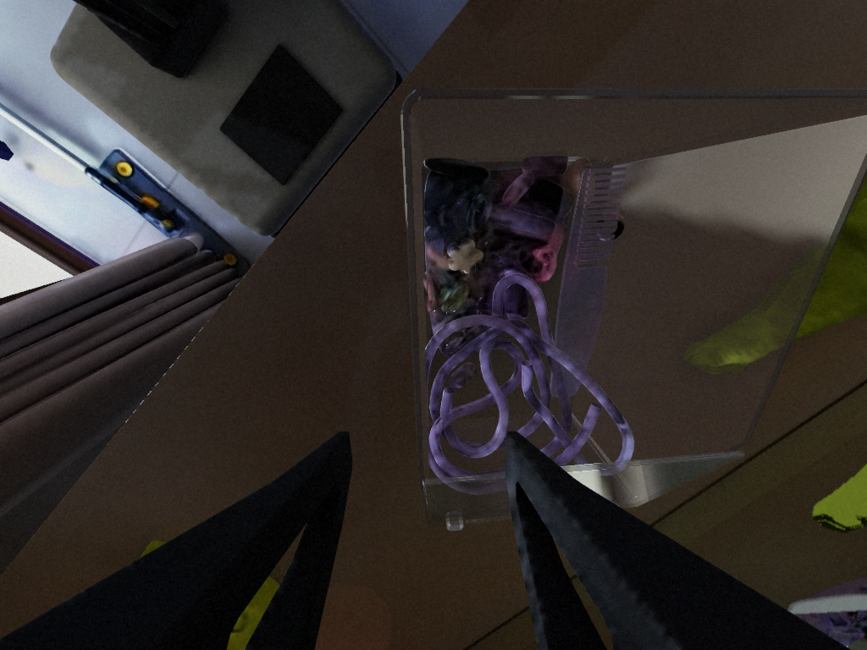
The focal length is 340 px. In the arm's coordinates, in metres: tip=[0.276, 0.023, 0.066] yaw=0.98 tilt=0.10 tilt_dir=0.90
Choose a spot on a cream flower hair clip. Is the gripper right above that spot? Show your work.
Cream flower hair clip: pixel (465, 254)
Where the gripper would land: (423, 401)
Gap right in the image: about 0.027 m
Gap up in the image: about 0.043 m
Image right, in the arm's axes = (cos(yaw), sin(yaw)) = (cos(0.98), sin(0.98)) = (0.557, 0.830)
Image up, in the arm's axes = (-sin(yaw), cos(yaw)) = (-0.830, 0.557)
Move = gap right * image right + gap up * image up = 0.027 * (0.557, 0.830) + 0.043 * (-0.830, 0.557) = (-0.021, 0.046) m
Target = tip + move = (0.276, 0.023) + (-0.021, 0.046) = (0.255, 0.069) m
Distance to move = sqrt((-0.021)^2 + 0.046^2) = 0.051 m
Lined up (within 0.02 m)? 0.051 >= 0.02, so no
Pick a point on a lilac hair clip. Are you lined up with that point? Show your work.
Lilac hair clip: pixel (523, 223)
Where the gripper would land: (423, 401)
Gap right in the image: about 0.059 m
Gap up in the image: about 0.057 m
Image right, in the arm's axes = (cos(yaw), sin(yaw)) = (cos(0.98), sin(0.98)) = (0.557, 0.830)
Image up, in the arm's axes = (-sin(yaw), cos(yaw)) = (-0.830, 0.557)
Move = gap right * image right + gap up * image up = 0.059 * (0.557, 0.830) + 0.057 * (-0.830, 0.557) = (-0.014, 0.081) m
Target = tip + move = (0.276, 0.023) + (-0.014, 0.081) = (0.262, 0.104) m
Distance to move = sqrt((-0.014)^2 + 0.081^2) = 0.082 m
Lined up (within 0.02 m)? 0.082 >= 0.02, so no
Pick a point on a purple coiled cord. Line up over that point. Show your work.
Purple coiled cord: pixel (527, 343)
Where the gripper would land: (423, 401)
Gap right in the image: about 0.059 m
Gap up in the image: about -0.002 m
Image right, in the arm's axes = (cos(yaw), sin(yaw)) = (cos(0.98), sin(0.98)) = (0.557, 0.830)
Image up, in the arm's axes = (-sin(yaw), cos(yaw)) = (-0.830, 0.557)
Move = gap right * image right + gap up * image up = 0.059 * (0.557, 0.830) + (-0.002) * (-0.830, 0.557) = (0.035, 0.048) m
Target = tip + move = (0.276, 0.023) + (0.035, 0.048) = (0.311, 0.071) m
Distance to move = sqrt(0.035^2 + 0.048^2) = 0.059 m
Lined up before moving (within 0.02 m)? 0.059 >= 0.02, so no
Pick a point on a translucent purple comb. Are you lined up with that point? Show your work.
Translucent purple comb: pixel (586, 316)
Where the gripper would land: (423, 401)
Gap right in the image: about 0.100 m
Gap up in the image: about 0.005 m
Image right, in the arm's axes = (cos(yaw), sin(yaw)) = (cos(0.98), sin(0.98)) = (0.557, 0.830)
Image up, in the arm's axes = (-sin(yaw), cos(yaw)) = (-0.830, 0.557)
Move = gap right * image right + gap up * image up = 0.100 * (0.557, 0.830) + 0.005 * (-0.830, 0.557) = (0.052, 0.086) m
Target = tip + move = (0.276, 0.023) + (0.052, 0.086) = (0.328, 0.109) m
Distance to move = sqrt(0.052^2 + 0.086^2) = 0.100 m
Lined up (within 0.02 m)? 0.100 >= 0.02, so no
